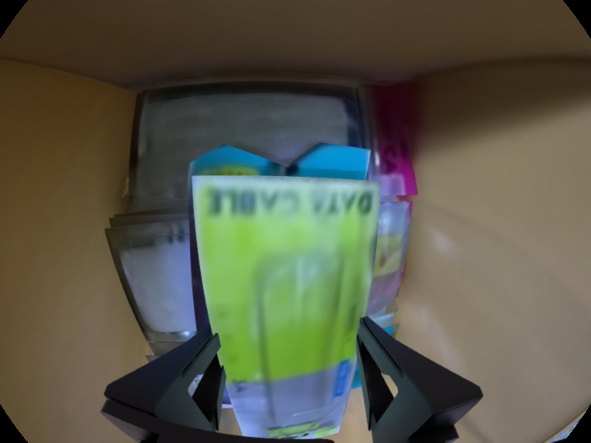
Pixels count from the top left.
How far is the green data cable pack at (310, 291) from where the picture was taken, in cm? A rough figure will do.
Close to 10 centimeters.

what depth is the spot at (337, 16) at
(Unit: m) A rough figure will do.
Looks like 0.07 meters.

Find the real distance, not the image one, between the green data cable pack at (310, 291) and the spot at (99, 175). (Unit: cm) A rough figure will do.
Looks like 16 centimeters.

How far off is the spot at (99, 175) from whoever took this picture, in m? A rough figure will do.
Approximately 0.13 meters.

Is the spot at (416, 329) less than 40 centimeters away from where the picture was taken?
yes

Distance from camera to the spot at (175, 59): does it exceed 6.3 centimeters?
yes

